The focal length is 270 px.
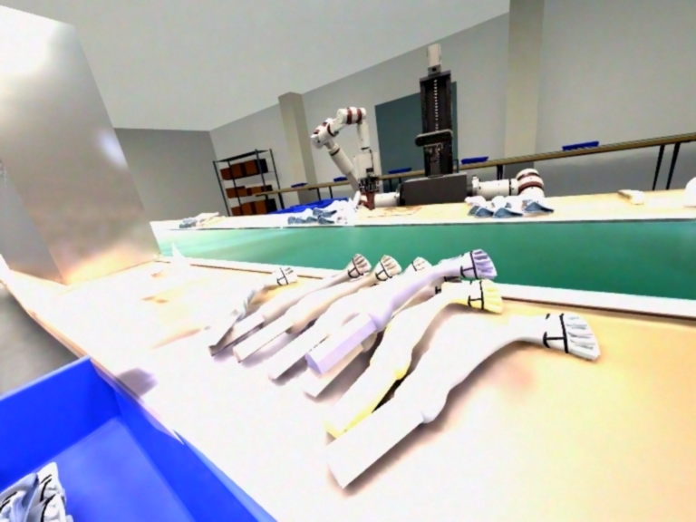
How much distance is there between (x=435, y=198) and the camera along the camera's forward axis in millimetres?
1208

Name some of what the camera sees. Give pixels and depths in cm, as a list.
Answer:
- leg model (410, 325): 24.8 cm

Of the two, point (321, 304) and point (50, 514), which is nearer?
point (50, 514)

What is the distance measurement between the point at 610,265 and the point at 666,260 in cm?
7.0

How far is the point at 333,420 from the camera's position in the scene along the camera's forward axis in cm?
18.4

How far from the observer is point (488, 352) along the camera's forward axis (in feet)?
0.739

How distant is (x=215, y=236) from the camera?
117.1cm

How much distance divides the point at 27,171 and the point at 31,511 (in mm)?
752

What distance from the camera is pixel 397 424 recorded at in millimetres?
172

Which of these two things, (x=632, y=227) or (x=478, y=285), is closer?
(x=478, y=285)

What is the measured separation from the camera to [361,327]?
0.786 ft

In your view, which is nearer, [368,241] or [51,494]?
[51,494]

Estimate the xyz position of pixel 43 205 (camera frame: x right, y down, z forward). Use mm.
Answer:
(-727, -133, 641)

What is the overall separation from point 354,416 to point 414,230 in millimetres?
620

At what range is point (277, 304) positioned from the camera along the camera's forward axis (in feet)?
1.137

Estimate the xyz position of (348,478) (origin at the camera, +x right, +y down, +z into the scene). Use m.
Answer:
(0.000, 0.125, 0.154)

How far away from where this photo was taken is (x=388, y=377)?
216 mm

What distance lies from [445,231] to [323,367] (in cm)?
57.4
